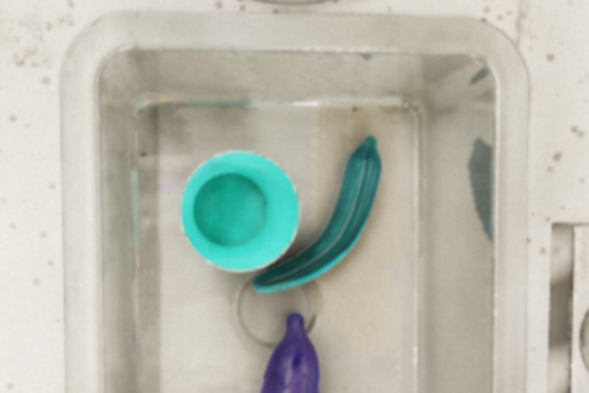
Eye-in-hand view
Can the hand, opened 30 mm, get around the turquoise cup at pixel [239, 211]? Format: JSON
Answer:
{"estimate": false}
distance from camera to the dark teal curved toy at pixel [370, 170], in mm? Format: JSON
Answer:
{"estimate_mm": 332}
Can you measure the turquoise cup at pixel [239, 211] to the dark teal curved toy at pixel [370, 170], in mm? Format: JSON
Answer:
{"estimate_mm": 65}
